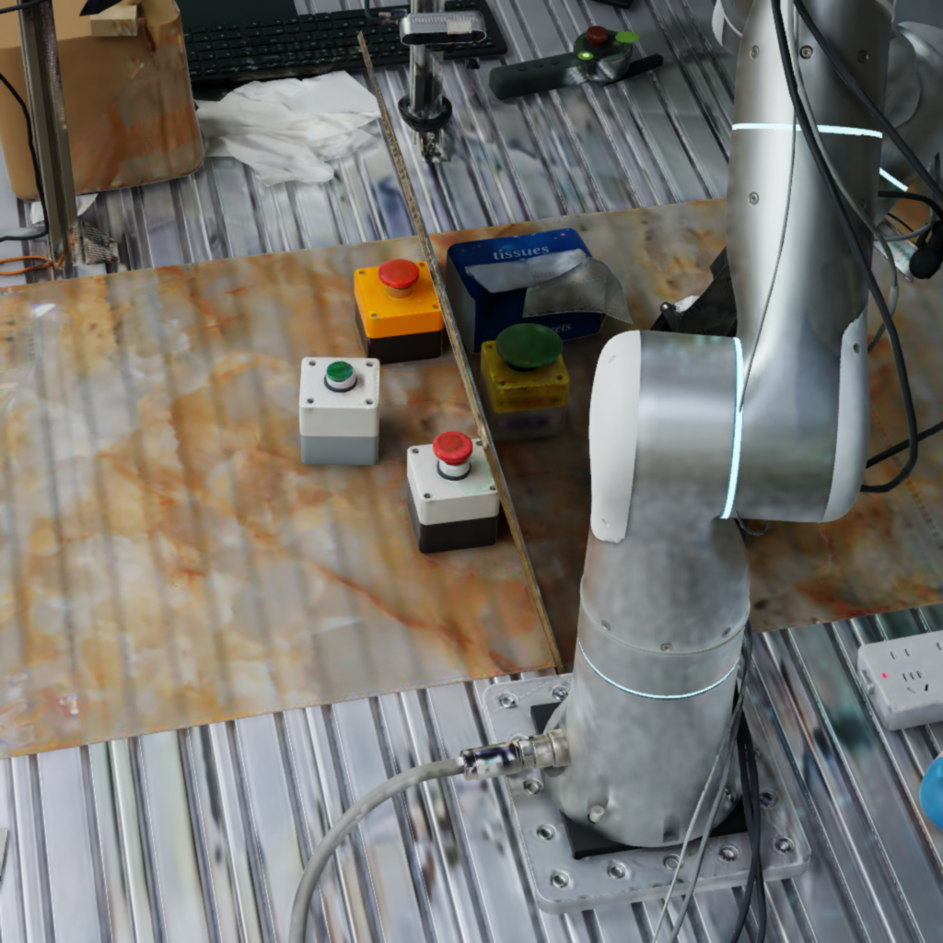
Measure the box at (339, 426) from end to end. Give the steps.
Physical size ≈ 9.9 cm
Edge pixels: (339, 357), (339, 465)
Size in the image = 465 - 357 = 108 px
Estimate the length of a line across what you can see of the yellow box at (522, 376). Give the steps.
Physical size ≈ 10.8 cm
Edge pixels: (517, 324), (530, 438)
Size in the image = sqrt((530 - 517)^2 + (438 - 324)^2) = 115 px
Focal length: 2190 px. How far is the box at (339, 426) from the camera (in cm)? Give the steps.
Depth = focal length * physical size / size in the image = 2190 * 9.9 / 108 = 200.8 cm
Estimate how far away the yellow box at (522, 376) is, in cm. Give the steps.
Depth = focal length * physical size / size in the image = 2190 * 10.8 / 115 = 205.7 cm
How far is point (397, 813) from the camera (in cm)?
174.2
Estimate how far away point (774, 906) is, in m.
1.677
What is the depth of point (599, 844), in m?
1.683
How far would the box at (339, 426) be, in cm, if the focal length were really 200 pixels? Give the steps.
Depth = focal length * physical size / size in the image = 200 * 9.9 / 108 = 18.3 cm
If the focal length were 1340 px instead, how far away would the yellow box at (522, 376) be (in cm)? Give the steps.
Depth = focal length * physical size / size in the image = 1340 * 10.8 / 115 = 125.8 cm
